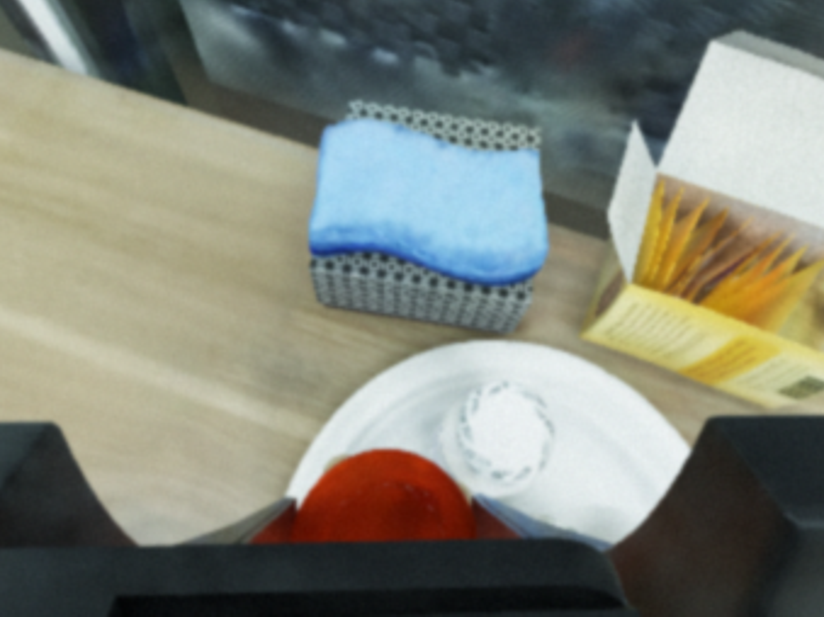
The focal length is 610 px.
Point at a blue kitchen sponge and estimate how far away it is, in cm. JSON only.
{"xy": [460, 193], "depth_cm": 29.2}
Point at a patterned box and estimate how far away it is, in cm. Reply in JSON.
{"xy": [363, 273], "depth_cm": 29.4}
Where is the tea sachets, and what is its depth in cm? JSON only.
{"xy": [747, 297], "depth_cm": 29.9}
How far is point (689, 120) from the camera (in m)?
0.304
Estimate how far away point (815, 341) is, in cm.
31.6
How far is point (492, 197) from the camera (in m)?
0.293
